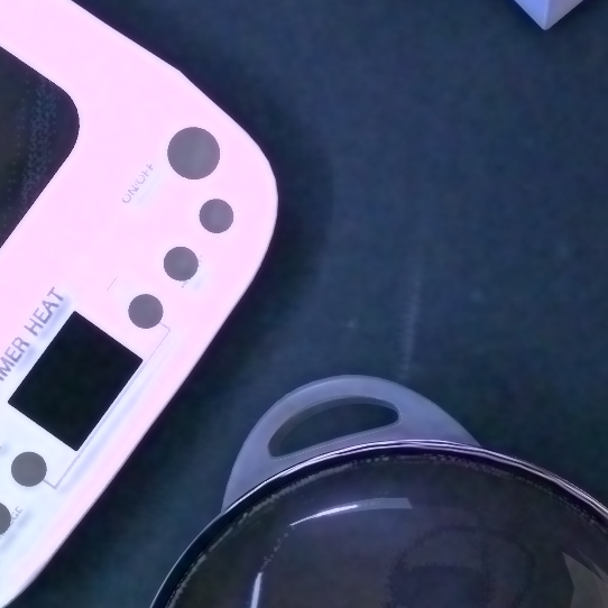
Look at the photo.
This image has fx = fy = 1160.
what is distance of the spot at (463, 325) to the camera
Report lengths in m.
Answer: 0.302 meters
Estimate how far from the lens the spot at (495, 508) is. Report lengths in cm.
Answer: 22.5 centimeters
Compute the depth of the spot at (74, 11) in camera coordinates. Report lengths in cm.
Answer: 29.5 centimeters
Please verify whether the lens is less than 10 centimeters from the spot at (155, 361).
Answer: no
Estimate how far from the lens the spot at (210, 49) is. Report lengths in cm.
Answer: 32.5 centimeters
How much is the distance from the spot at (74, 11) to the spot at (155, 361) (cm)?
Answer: 9.2 centimeters
